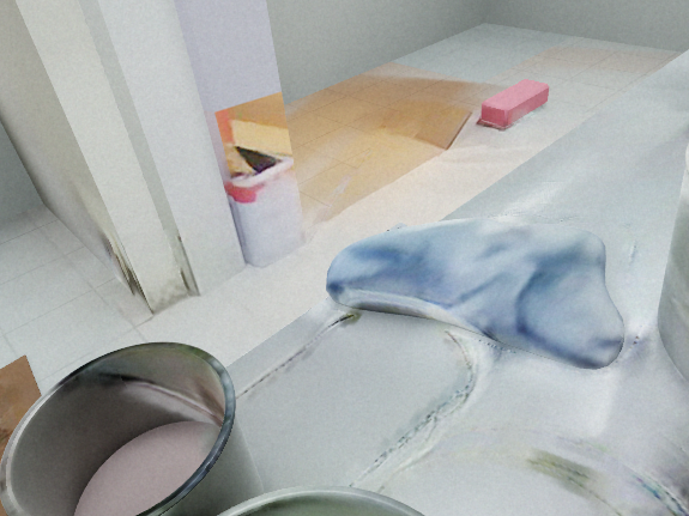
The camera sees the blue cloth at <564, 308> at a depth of 392 mm.
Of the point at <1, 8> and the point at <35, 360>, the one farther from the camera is the point at <35, 360>.
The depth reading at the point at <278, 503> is 247 mm.
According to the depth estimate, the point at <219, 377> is 280 mm from the camera.
